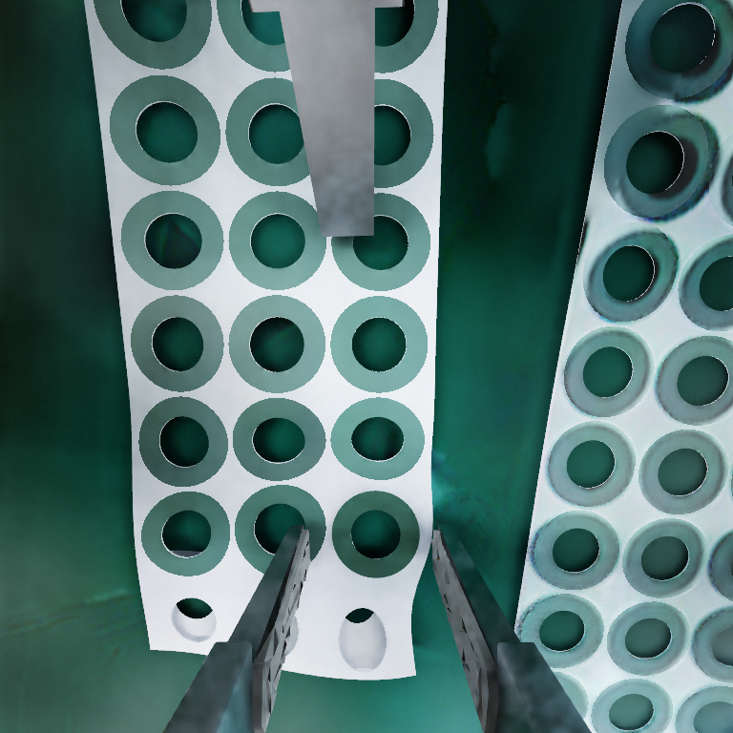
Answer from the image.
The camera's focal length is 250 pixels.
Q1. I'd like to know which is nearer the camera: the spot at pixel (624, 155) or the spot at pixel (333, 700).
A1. the spot at pixel (624, 155)

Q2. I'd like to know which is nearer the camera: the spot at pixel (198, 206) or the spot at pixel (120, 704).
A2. the spot at pixel (198, 206)

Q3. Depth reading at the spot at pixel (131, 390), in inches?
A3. roughly 3.4in

